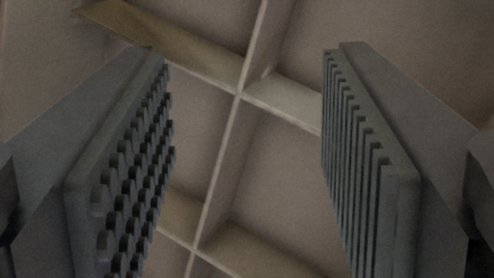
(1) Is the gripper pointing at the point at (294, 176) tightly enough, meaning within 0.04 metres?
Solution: No
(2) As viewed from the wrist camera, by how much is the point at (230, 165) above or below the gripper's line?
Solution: 0.062 metres down
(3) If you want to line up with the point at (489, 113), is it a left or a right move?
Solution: Right
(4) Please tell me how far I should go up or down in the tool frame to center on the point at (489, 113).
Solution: 0.031 metres down
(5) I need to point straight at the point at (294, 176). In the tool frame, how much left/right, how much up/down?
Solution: 0.019 metres right and 0.070 metres down
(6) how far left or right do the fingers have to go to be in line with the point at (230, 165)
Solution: 0.008 metres left
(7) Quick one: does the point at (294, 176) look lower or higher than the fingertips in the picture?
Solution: Lower
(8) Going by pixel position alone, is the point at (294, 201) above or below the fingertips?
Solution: Below
